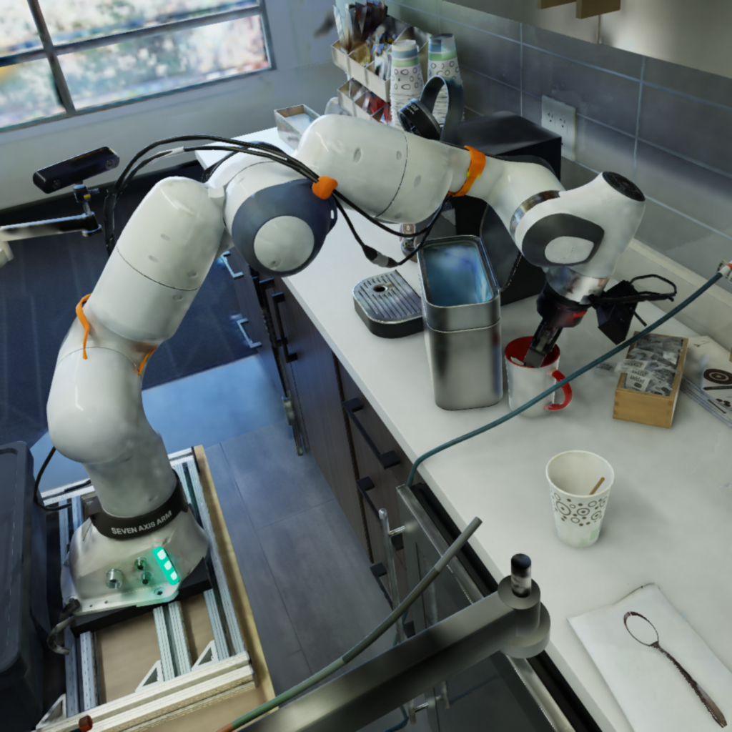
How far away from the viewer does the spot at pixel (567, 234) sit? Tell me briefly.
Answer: 39.3 inches.
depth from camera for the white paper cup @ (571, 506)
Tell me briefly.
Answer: 39.4 inches or so.
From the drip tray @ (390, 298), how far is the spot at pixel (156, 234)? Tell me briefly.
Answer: roughly 30.7 inches
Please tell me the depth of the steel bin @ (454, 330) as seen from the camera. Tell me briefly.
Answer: About 48.4 inches.
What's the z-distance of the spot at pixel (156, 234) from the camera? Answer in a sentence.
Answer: The camera is 33.7 inches from the spot at pixel (156, 234).
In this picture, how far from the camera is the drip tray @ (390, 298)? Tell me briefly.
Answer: 62.2 inches.
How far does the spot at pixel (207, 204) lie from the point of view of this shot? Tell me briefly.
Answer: 34.1 inches.
